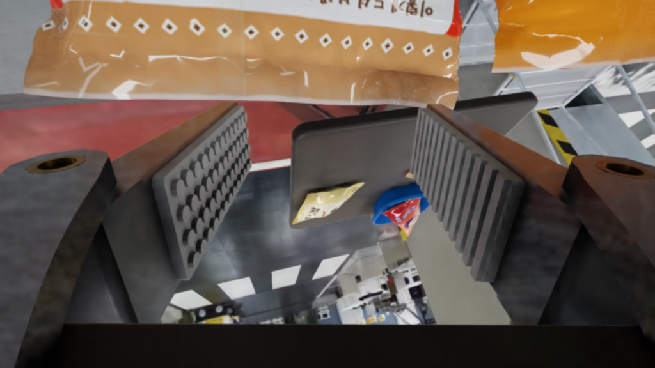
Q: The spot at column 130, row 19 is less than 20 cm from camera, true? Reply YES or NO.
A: YES
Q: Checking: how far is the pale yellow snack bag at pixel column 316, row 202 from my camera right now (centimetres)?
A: Looks like 109.2 cm.
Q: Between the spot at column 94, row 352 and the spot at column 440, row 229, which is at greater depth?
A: I think the spot at column 440, row 229.
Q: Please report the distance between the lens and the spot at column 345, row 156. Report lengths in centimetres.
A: Maybe 93.4 cm.
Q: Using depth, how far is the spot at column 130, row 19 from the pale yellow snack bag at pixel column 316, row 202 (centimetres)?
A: Just about 99.4 cm.
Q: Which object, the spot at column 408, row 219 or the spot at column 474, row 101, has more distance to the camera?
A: Looks like the spot at column 408, row 219.
